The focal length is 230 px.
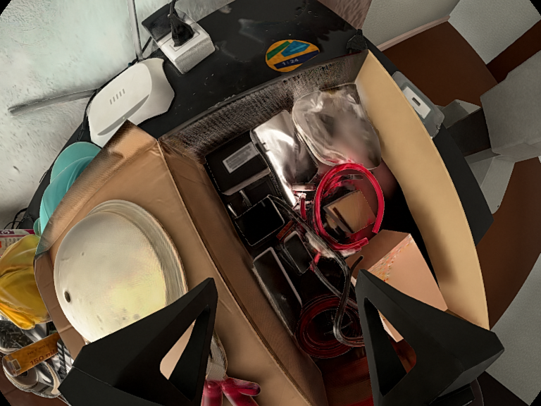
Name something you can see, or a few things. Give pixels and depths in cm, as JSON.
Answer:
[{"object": "white router", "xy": [130, 88], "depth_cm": 29.0}, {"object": "white socket box", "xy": [168, 32], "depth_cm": 27.4}]

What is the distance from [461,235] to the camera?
16.3cm

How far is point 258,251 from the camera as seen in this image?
0.858 feet

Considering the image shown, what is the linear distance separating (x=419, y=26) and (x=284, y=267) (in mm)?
1765

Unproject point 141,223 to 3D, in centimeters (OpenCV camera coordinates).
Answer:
(-9.9, 1.6, 15.6)

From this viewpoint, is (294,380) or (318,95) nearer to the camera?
(294,380)

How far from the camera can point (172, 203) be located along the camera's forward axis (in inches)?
6.57

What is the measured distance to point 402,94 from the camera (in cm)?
16.0

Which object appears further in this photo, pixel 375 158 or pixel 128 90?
pixel 128 90

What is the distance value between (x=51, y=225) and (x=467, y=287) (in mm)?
462

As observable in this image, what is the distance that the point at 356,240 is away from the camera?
0.255 m

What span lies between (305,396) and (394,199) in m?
0.238

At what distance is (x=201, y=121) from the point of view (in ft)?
0.577

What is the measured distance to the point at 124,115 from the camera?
0.963 feet

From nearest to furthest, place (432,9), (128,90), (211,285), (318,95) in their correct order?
(211,285), (318,95), (128,90), (432,9)

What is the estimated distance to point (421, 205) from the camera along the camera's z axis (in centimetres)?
21.7

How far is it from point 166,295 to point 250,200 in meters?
0.151

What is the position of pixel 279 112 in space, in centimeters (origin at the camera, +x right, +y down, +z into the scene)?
(0.9, -9.0, 21.5)
